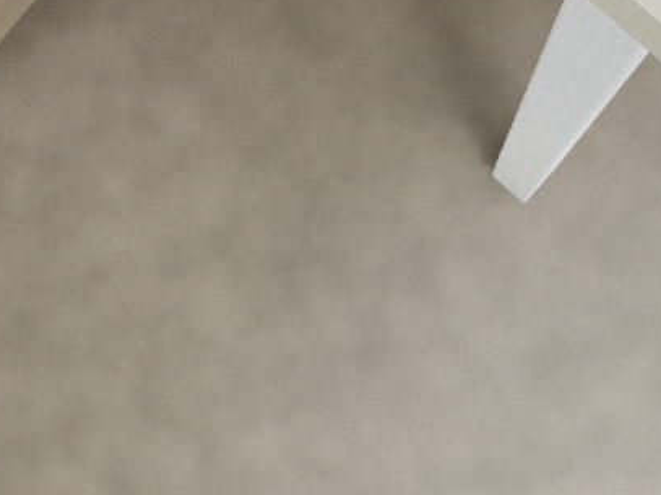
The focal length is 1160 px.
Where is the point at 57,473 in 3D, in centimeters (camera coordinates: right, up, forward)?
(-25.0, -20.7, 105.4)

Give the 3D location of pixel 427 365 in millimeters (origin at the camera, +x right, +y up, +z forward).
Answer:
(87, -106, 1033)

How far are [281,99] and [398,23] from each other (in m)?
0.126

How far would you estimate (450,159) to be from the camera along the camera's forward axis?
41.09 inches

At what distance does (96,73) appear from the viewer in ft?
3.532

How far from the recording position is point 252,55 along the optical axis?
1.065 m

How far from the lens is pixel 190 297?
1055mm

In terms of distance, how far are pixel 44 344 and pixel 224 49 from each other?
31.7 cm

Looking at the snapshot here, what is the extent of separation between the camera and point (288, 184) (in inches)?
41.52

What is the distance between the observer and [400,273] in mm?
1041

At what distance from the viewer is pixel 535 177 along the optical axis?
883 mm

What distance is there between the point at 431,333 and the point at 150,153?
0.305 meters

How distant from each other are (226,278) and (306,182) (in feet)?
0.371

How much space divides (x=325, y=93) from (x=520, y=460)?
1.225ft

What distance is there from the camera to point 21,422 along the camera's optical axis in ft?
3.479

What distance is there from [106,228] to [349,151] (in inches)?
9.21

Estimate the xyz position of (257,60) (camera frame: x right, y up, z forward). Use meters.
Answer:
(-0.066, 0.169, 1.065)

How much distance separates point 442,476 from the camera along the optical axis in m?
1.025
